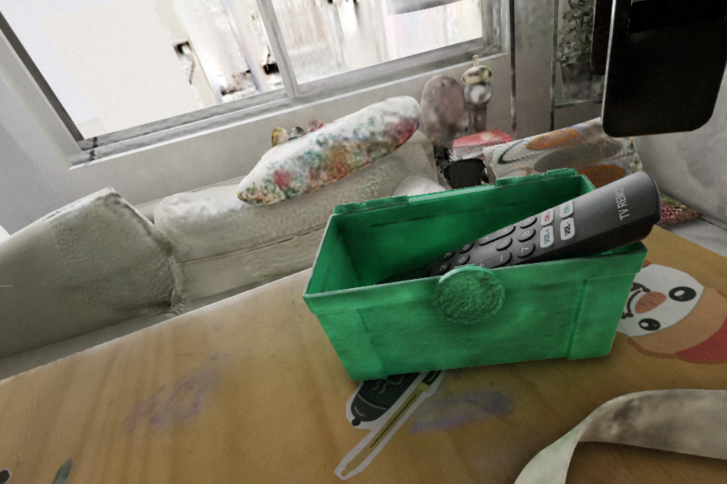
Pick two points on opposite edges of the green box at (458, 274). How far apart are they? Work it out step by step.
Real span ≈ 14.1 cm
Opposite edges: (303, 290), (646, 255)
Apparent span = √((646 - 303)² + (290 - 255)²) = 345 px
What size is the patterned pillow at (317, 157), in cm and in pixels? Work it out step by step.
Real span ≈ 68.1 cm
Opposite edges: (235, 192), (421, 114)
Apparent span = √((421 - 235)² + (192 - 114)²) = 202 px
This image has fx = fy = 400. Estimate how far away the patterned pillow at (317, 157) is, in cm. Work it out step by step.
Distance = focal length · real span / apparent span = 400 · 68.1 / 202 = 134.9 cm
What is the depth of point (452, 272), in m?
0.161
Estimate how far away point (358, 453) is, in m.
0.178
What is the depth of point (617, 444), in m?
0.160
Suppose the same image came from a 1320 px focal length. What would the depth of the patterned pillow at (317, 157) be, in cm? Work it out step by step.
Distance = focal length · real span / apparent span = 1320 · 68.1 / 202 = 445.0 cm
